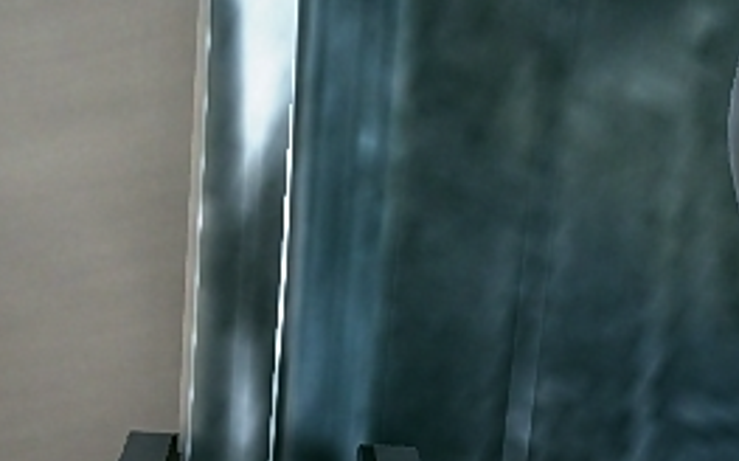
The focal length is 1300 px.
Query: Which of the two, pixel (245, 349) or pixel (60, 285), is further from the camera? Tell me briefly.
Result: As for pixel (245, 349) and pixel (60, 285), the farther away is pixel (60, 285).
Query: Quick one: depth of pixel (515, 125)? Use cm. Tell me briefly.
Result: Pixel (515, 125) sits 15.2 cm from the camera.
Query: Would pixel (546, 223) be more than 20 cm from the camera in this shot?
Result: No
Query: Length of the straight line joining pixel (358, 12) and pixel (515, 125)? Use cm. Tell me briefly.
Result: The actual distance between pixel (358, 12) and pixel (515, 125) is close to 2.4 cm.
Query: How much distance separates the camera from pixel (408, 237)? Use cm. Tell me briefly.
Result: The z-distance from the camera to pixel (408, 237) is 15.4 cm.
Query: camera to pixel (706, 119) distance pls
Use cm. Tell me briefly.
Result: From the lens, pixel (706, 119) is about 15.4 cm away.
